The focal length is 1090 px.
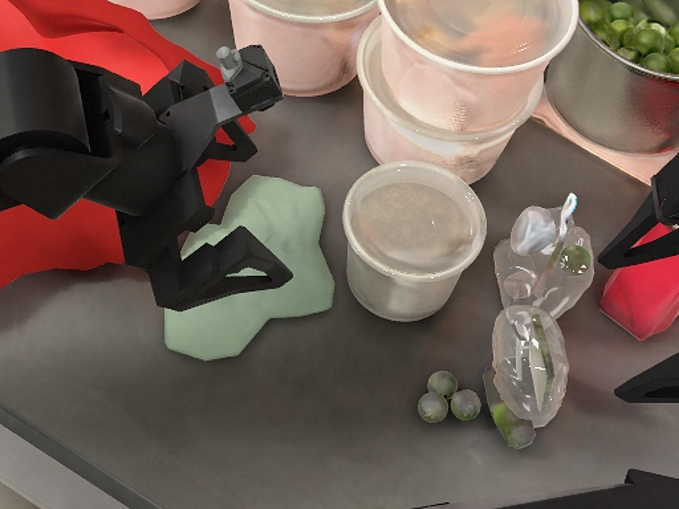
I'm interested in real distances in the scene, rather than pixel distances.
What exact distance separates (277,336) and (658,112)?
1.114 feet

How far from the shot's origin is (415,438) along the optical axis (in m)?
0.745

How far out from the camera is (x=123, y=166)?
1.965ft

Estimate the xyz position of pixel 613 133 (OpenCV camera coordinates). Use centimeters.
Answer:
(21.9, -9.7, 87.5)

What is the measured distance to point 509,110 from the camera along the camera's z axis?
0.784 meters

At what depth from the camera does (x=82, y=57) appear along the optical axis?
874 mm

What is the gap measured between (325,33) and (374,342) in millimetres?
236

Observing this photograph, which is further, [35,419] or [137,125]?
[35,419]

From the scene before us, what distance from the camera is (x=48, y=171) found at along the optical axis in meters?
0.564

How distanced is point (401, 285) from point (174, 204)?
0.190 meters

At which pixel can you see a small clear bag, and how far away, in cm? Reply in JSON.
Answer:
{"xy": [555, 281], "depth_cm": 74.6}

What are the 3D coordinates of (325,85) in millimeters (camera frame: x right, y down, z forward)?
(-11, -137, 889)

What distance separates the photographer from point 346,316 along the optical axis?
2.595 ft

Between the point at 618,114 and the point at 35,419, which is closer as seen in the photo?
the point at 35,419

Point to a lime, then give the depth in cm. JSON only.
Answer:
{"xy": [619, 37], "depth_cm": 91.0}

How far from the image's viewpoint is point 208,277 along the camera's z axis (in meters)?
0.622

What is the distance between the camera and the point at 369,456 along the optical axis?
28.92 inches

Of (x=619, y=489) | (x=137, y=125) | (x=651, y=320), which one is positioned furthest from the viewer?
(x=651, y=320)

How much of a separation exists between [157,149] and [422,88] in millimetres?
222
